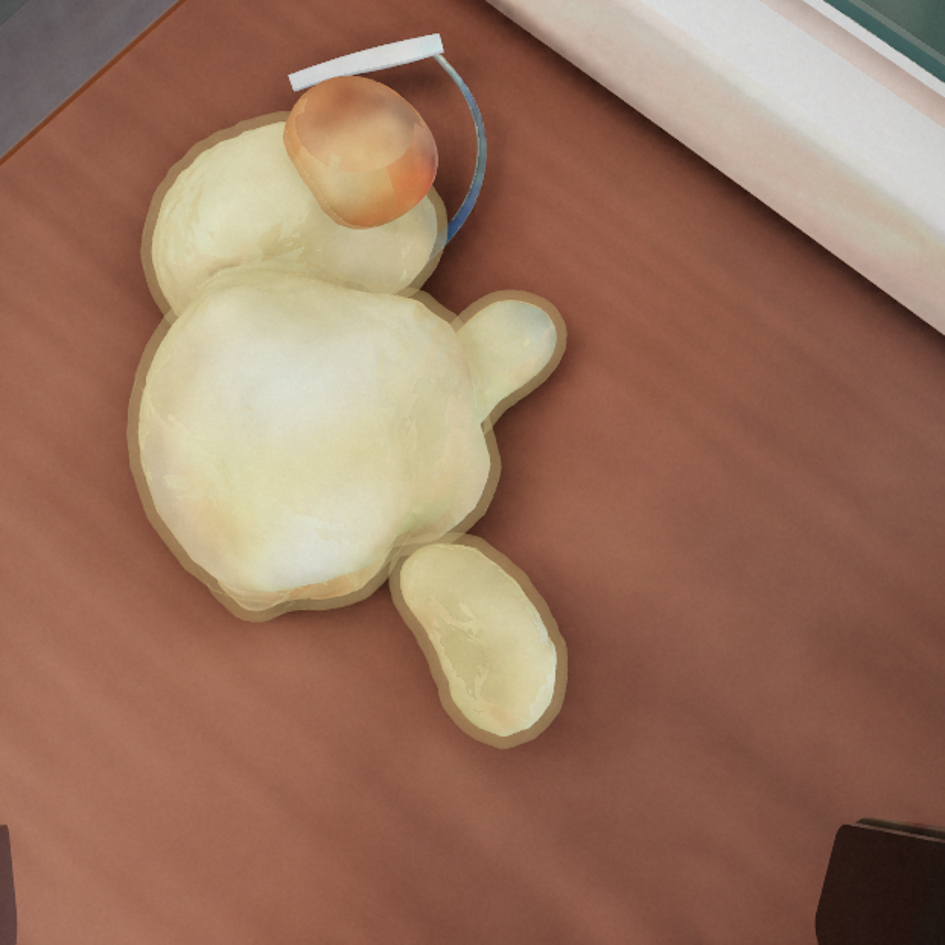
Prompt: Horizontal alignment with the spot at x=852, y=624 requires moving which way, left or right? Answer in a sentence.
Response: The lateral correction needed for the spot at x=852, y=624 is to the right.

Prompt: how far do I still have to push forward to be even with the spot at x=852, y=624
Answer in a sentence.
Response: In the gripper's forward direction, the gap from the tips to the spot at x=852, y=624 measures 6.4 cm.

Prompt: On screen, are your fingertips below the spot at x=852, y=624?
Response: Yes.

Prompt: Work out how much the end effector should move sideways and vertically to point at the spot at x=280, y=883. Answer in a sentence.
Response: To line the gripper up with the spot at x=280, y=883, it should move 0.9 cm to the left and 4.6 cm down.

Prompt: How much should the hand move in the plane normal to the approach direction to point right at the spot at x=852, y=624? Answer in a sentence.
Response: The in-plane displacement from the gripper axis to the spot at x=852, y=624 amounts to 5.9 cm to the right and 2.9 cm down.

